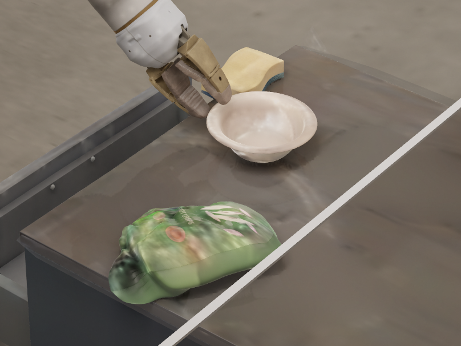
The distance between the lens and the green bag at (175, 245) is 2.00 m.
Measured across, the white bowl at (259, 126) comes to 0.15 m.
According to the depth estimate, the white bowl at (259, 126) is 2.30 m from the camera.
